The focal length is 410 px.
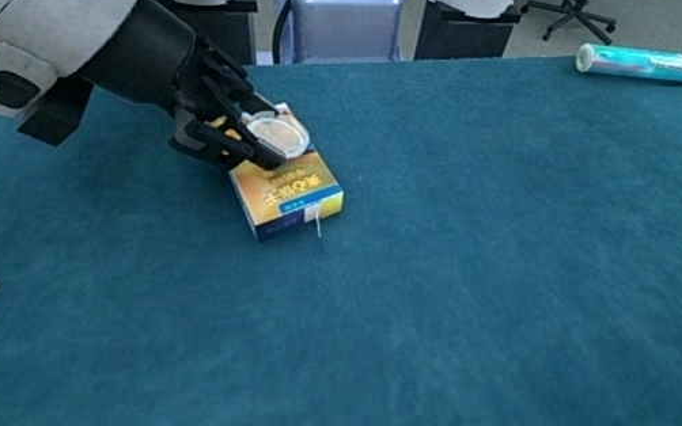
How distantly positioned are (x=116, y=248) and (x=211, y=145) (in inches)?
5.48

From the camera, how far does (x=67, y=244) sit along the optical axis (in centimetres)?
38.9

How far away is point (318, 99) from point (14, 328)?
352mm

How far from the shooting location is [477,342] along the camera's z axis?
0.351 meters

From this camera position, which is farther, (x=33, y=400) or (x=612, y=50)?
(x=612, y=50)

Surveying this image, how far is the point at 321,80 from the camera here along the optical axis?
0.549 m

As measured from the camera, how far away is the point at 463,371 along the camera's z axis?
339 millimetres

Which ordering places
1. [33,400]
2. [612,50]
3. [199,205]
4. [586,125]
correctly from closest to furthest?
[33,400], [199,205], [586,125], [612,50]

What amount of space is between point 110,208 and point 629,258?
20.21 inches

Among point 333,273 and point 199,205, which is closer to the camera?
point 333,273

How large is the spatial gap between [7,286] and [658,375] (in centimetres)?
52.4

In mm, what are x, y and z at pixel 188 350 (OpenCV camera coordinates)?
(-105, 92, 343)

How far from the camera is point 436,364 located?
0.341 meters

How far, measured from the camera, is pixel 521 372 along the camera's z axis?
33.9 centimetres

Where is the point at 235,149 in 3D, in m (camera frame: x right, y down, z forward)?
(-0.078, -0.055, 0.328)

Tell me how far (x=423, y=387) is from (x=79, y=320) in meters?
0.260

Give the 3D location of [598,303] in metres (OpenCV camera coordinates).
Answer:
(0.246, 0.080, 0.374)

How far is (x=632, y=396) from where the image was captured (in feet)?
1.083

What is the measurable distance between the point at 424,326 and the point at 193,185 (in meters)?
0.260

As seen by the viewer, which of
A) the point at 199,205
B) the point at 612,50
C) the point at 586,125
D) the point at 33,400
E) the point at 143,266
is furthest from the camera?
the point at 612,50

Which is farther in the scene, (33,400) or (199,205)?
(199,205)

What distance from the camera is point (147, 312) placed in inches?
14.10

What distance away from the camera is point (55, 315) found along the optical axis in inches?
13.98
